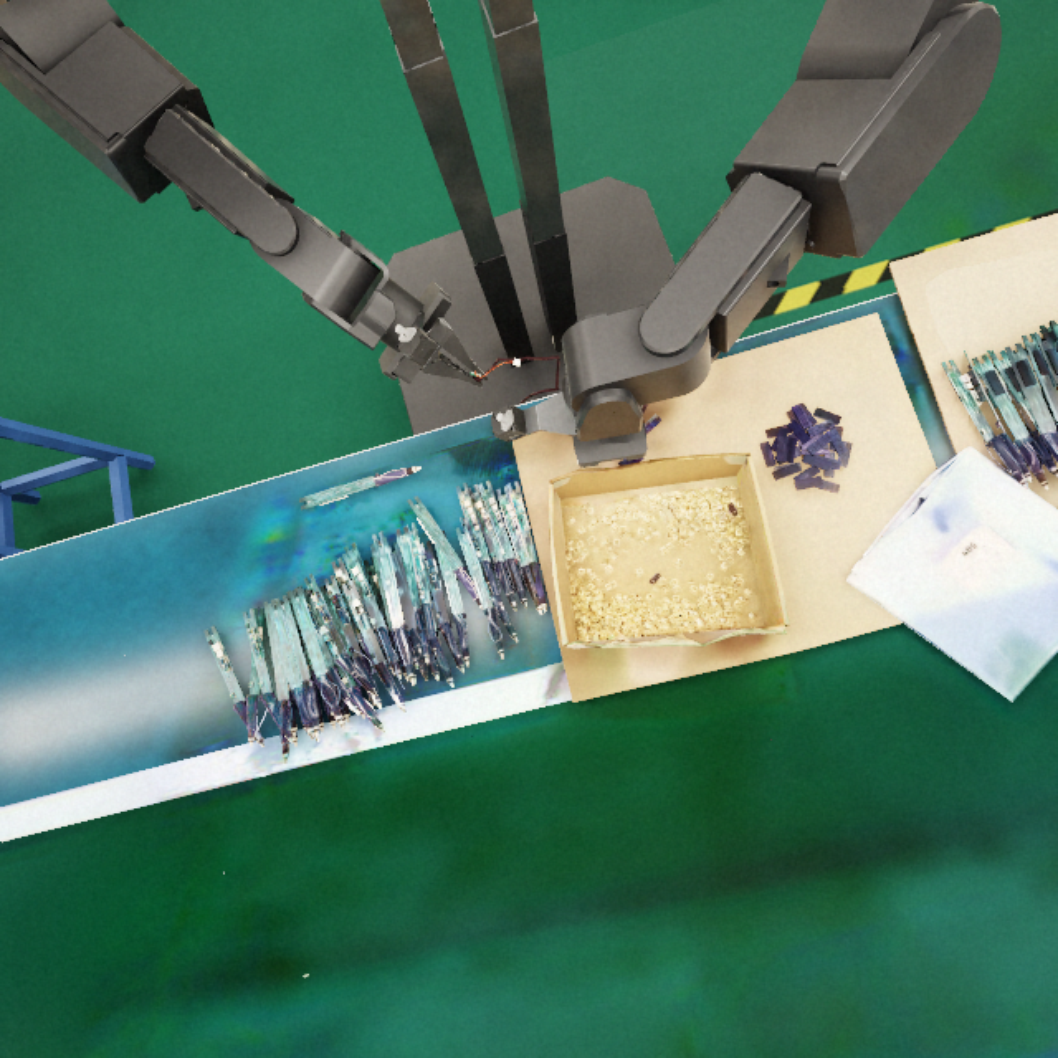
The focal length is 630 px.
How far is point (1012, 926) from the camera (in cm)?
57.9
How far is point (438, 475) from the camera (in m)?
0.731
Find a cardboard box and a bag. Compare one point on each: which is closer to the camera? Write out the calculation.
Cardboard box: at (643, 505), depth: about 68.7 cm
Bag: at (1005, 629), depth: about 61.6 cm
Comparison: 61.6 < 68.7
Closer: bag
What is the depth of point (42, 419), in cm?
169.1
